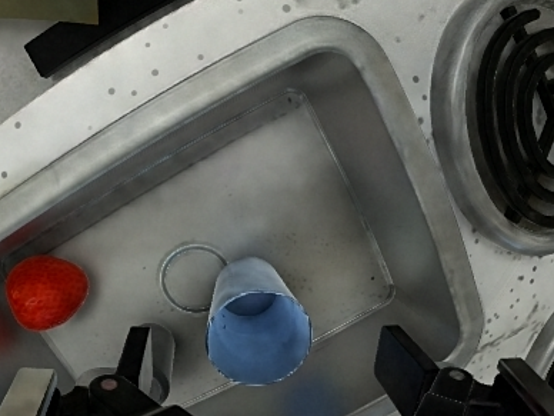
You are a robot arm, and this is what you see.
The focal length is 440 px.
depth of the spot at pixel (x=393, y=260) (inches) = 9.7
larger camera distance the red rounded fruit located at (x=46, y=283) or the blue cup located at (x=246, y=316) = blue cup
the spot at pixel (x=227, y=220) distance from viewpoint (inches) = 9.6
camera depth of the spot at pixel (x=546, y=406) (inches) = 3.7
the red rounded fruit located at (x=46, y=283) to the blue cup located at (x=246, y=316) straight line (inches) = 4.5
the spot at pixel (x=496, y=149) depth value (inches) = 6.7
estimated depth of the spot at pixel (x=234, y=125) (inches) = 9.2
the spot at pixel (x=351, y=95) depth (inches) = 7.5
